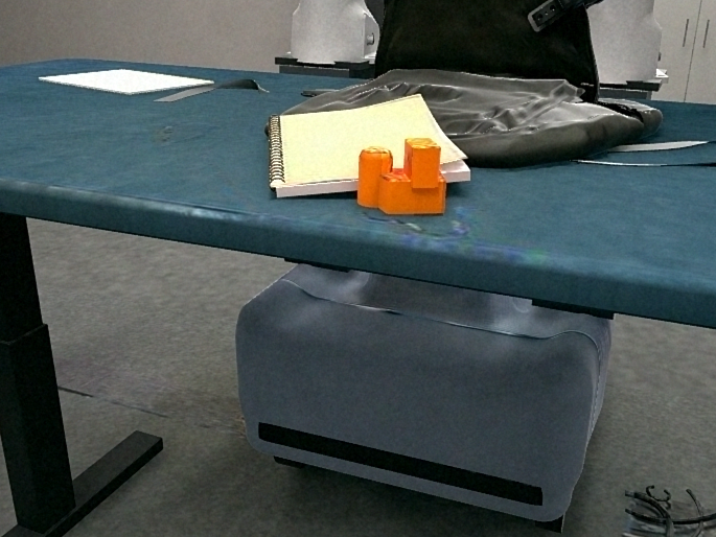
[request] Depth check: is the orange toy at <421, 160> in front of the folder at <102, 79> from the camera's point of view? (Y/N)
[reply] Y
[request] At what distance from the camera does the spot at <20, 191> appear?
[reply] 575mm
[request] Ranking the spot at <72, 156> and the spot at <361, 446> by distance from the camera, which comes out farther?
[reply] the spot at <361, 446>
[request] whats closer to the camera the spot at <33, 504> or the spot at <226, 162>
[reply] the spot at <226, 162>
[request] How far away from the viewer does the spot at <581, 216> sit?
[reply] 515mm
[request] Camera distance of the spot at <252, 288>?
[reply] 2361mm
